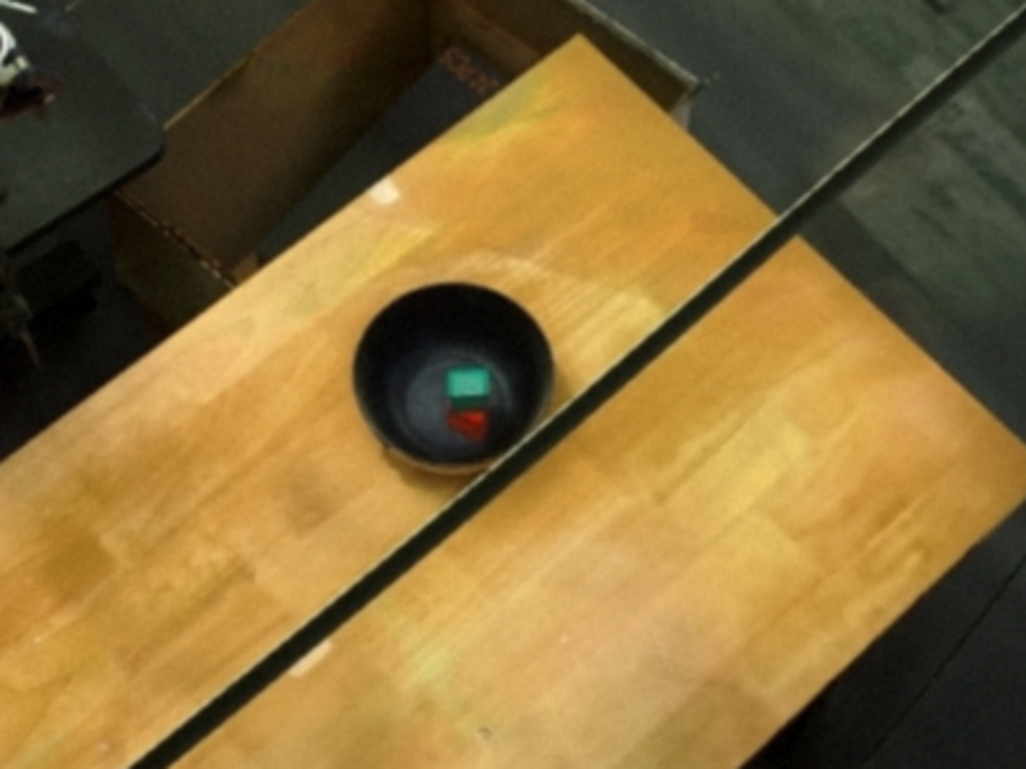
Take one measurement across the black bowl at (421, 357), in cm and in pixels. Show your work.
Physical size ≈ 16.7 cm
Opposite edges: (384, 444), (522, 305)
Size in pixels = √((522 - 384)² + (444 - 305)²) = 196 px
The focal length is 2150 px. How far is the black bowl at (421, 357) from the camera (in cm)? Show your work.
Depth = focal length × physical size / size in pixels = 2150 × 16.7 / 196 = 183.2 cm
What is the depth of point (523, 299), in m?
1.928
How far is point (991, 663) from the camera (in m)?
2.531
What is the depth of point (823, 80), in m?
2.930
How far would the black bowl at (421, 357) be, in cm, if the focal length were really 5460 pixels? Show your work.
Depth = focal length × physical size / size in pixels = 5460 × 16.7 / 196 = 465.2 cm
